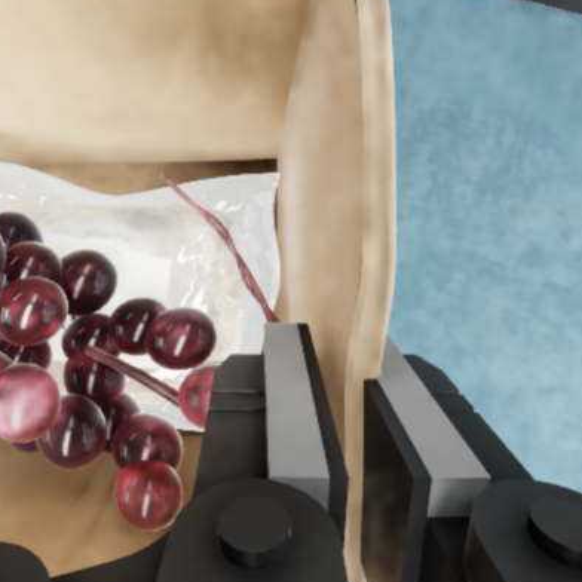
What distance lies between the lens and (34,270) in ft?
0.432

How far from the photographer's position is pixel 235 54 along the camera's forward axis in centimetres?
9.3

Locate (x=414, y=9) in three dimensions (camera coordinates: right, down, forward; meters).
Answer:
(0.064, -0.151, 0.253)

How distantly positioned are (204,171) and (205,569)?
0.619ft

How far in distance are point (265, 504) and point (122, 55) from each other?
91mm

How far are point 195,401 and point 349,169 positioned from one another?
84 mm

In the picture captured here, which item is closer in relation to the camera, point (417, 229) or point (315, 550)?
point (315, 550)

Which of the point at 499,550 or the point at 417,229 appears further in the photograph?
the point at 417,229

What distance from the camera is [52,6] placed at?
7.3 centimetres

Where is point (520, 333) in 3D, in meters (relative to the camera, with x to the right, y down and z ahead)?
(0.123, 0.022, 0.274)

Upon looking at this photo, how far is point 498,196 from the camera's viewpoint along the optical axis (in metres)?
0.266

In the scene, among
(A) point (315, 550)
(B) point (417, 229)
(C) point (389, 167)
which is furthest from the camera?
(B) point (417, 229)

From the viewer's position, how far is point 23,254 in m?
0.131

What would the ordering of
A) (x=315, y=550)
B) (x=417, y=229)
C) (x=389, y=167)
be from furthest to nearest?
(x=417, y=229) > (x=389, y=167) > (x=315, y=550)

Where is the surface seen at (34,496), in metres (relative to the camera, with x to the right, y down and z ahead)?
(-0.088, 0.069, 0.156)

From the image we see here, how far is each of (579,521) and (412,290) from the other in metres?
0.236

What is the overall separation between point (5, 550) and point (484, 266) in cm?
26.9

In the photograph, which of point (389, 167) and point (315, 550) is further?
point (389, 167)

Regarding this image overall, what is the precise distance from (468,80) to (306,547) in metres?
0.277

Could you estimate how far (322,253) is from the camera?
0.268 ft

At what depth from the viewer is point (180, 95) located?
4.52 inches

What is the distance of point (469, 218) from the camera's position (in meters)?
0.266

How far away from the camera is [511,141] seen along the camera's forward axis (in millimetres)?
264
